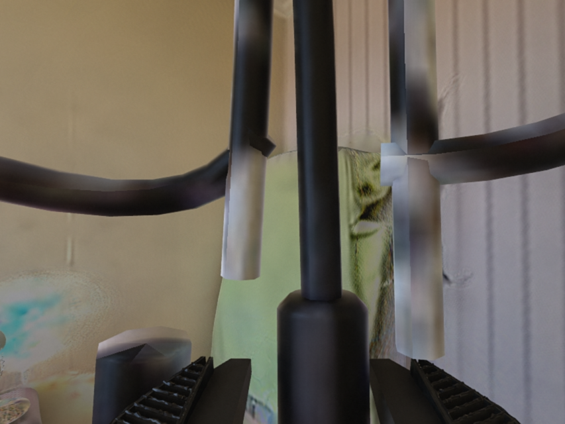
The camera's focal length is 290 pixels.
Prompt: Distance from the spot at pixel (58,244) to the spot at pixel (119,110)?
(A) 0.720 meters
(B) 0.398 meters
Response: (A)

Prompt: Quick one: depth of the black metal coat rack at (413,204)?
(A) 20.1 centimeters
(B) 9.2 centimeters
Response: (B)

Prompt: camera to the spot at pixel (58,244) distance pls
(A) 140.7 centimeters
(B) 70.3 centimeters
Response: (A)

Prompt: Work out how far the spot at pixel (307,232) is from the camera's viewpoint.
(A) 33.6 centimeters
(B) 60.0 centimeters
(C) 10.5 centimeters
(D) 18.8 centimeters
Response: (C)

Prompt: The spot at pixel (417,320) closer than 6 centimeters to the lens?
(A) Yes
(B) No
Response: (B)

